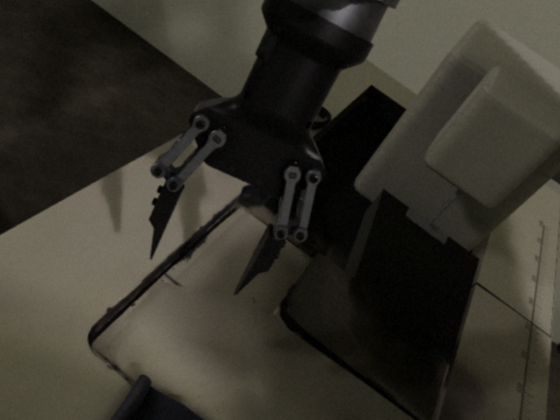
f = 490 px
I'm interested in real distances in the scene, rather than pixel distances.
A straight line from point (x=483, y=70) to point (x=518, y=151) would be 11.4 centimeters long.
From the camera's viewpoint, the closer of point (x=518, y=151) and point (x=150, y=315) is point (x=150, y=315).
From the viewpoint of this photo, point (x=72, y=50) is 182.5 centimeters away.
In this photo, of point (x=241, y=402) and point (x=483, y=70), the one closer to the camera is point (x=241, y=402).
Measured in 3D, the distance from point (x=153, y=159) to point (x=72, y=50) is 154.2 centimeters.
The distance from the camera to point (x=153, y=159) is 52.5 centimeters.
